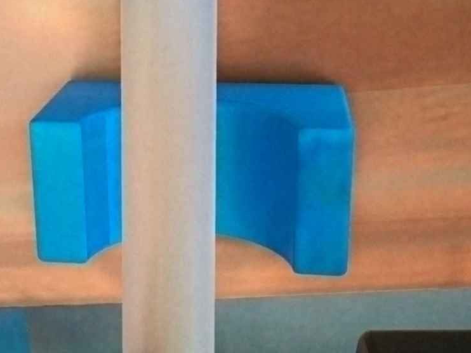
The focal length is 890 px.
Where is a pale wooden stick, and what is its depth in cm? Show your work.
Location: (174, 178)
Edges: (121, 124), (215, 124)
Span in pixels = 215 - 121 = 94 px
True span ≈ 1.5 cm
Distance from the camera = focal length * true span / span in pixels = 890 * 1.5 / 94 = 14.2 cm
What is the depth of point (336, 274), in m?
0.171
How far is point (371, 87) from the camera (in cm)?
19.2
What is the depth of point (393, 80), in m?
0.191
